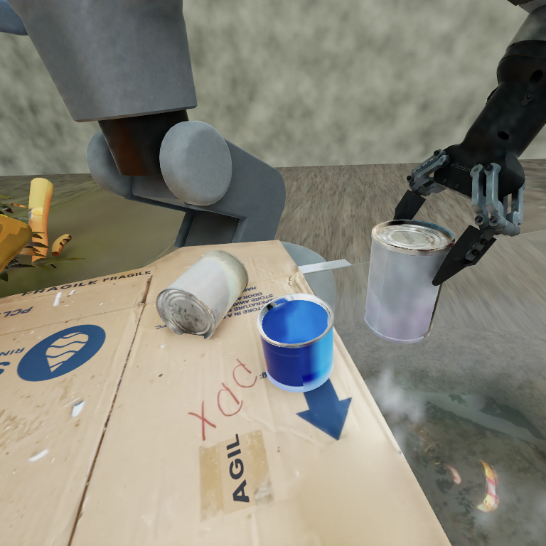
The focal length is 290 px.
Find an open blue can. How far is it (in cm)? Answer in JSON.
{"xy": [301, 350], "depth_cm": 23.6}
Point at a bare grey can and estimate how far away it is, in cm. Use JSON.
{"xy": [190, 298], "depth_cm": 31.7}
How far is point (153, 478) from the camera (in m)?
0.214
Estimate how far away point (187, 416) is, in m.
0.255
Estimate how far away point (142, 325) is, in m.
0.372
